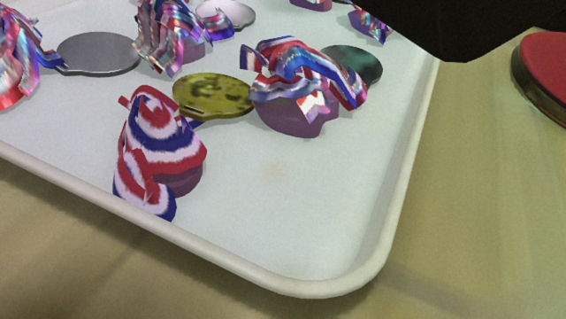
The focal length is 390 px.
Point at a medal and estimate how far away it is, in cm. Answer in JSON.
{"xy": [309, 105], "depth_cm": 16.9}
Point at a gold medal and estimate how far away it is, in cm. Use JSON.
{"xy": [148, 173], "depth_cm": 13.2}
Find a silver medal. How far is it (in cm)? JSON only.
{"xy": [161, 50], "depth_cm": 19.7}
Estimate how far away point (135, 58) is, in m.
0.20
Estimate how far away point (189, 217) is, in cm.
13.4
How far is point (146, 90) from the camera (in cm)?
15.0
